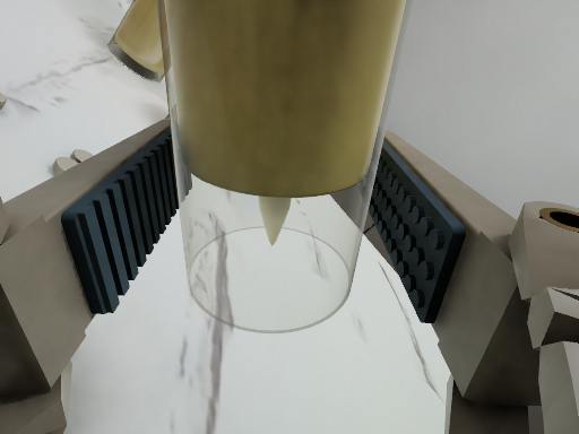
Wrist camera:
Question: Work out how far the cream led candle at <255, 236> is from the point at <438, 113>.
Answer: 5.0 ft

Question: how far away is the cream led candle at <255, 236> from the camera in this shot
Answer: 0.2 ft

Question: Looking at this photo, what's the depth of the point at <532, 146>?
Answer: 4.0 ft

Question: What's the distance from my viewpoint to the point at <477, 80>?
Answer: 4.3 ft

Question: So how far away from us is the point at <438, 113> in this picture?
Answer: 4.5 ft

